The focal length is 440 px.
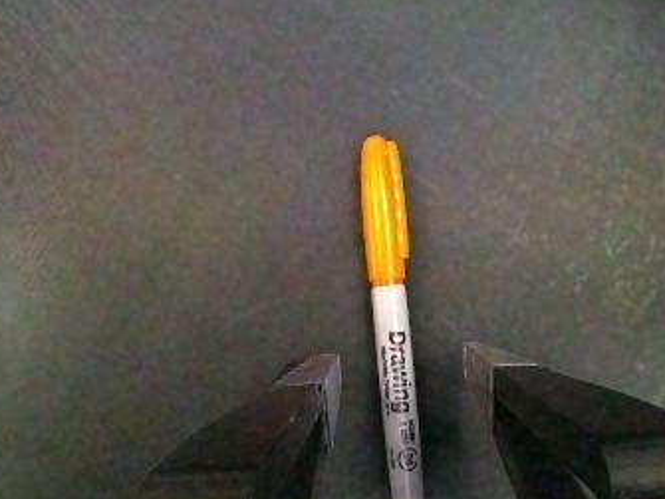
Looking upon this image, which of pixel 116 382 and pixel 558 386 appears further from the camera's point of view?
pixel 116 382

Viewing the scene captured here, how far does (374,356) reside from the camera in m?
0.155

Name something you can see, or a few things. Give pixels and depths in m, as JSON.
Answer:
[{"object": "orange pen cap", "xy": [388, 175], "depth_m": 0.152}, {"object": "marker pen", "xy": [388, 352], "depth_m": 0.143}]

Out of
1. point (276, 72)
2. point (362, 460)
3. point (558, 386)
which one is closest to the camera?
point (558, 386)

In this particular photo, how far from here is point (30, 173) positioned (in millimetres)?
178

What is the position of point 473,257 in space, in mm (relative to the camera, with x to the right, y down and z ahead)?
(54, 4, 157)

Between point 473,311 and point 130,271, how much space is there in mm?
125

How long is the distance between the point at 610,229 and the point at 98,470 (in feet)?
0.673

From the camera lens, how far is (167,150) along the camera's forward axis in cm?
17.4

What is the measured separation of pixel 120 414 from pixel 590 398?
0.503 feet

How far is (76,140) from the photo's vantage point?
0.178 meters

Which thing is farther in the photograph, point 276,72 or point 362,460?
point 276,72

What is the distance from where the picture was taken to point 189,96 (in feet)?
0.579

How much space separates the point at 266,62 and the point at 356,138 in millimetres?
43

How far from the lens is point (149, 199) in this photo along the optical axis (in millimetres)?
172

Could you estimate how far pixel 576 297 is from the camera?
151mm

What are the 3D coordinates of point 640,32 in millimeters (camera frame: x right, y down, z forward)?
(118, -80, 164)

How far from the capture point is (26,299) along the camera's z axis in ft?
0.561
